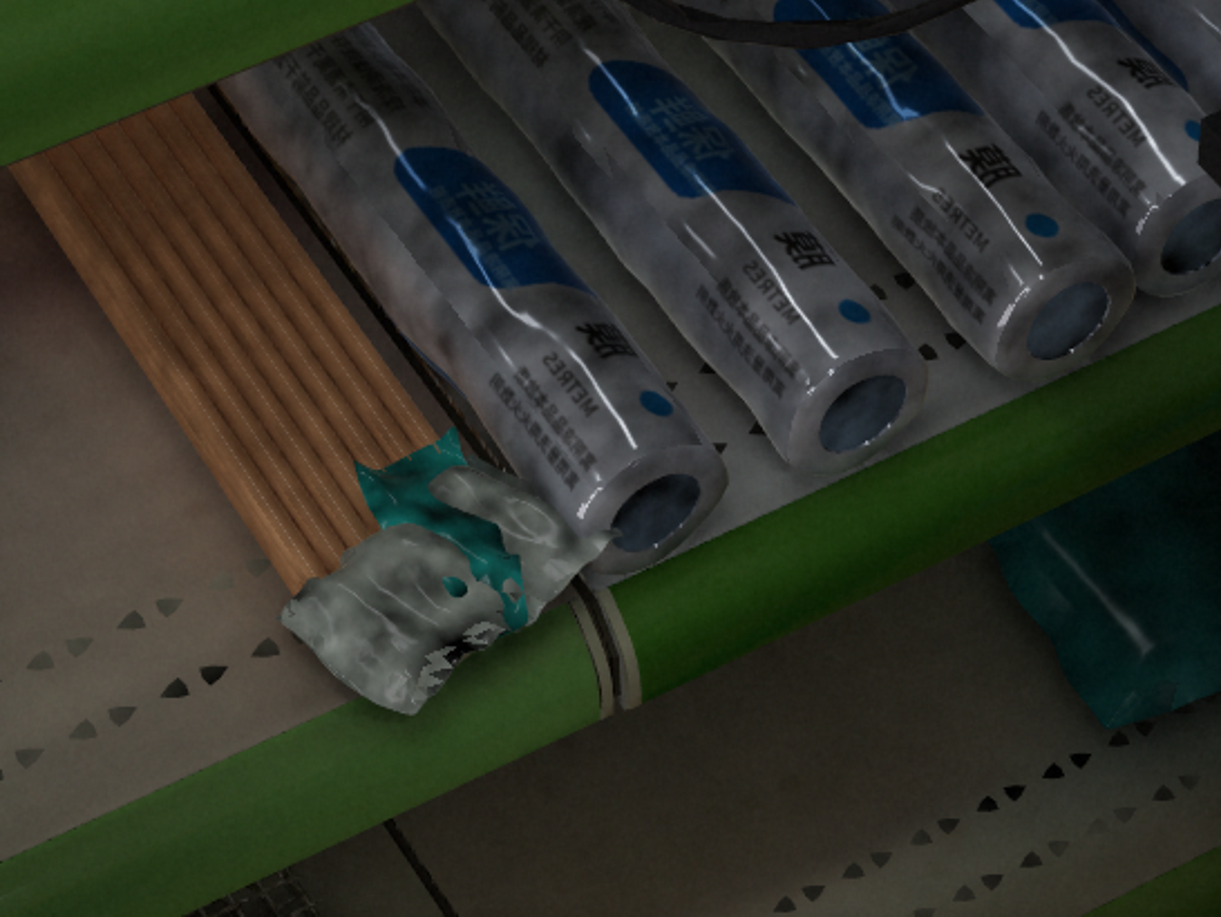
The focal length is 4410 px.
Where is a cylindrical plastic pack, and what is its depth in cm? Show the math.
Position in the image: (824, 423)
Edge pixels: (615, 254), (746, 145)
Size in pixels = √((746 - 615)² + (254 - 145)²) = 170 px
Physical size ≈ 4.5 cm
Distance = focal length · physical size / size in pixels = 4410 · 4.5 / 170 = 116.7 cm
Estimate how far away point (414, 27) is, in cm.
126.0
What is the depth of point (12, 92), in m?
0.874
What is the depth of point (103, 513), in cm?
113.9
